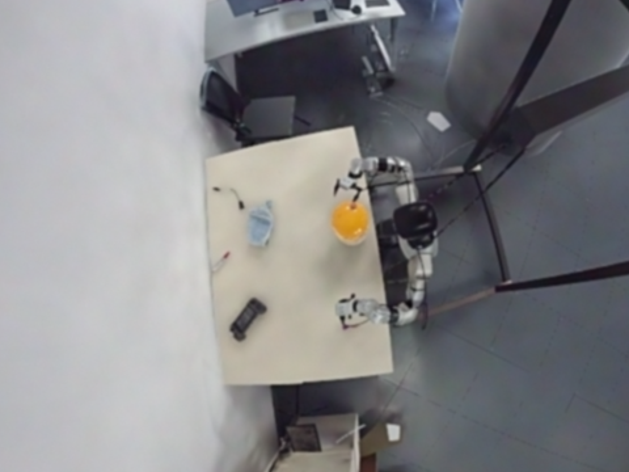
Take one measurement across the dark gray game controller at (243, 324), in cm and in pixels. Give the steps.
Actual size ≈ 22.2 cm
Opposite edges: (233, 338), (261, 301)
Apparent size = sqrt((261 - 233)^2 + (338 - 301)^2) = 46 px
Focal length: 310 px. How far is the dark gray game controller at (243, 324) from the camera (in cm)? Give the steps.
Distance = focal length * actual size / apparent size = 310 * 22.2 / 46 = 149.6 cm
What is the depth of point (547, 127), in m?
0.269
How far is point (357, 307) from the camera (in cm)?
112.7
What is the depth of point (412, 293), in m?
1.049
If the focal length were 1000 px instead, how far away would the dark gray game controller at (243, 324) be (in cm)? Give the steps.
Distance = focal length * actual size / apparent size = 1000 * 22.2 / 46 = 482.6 cm
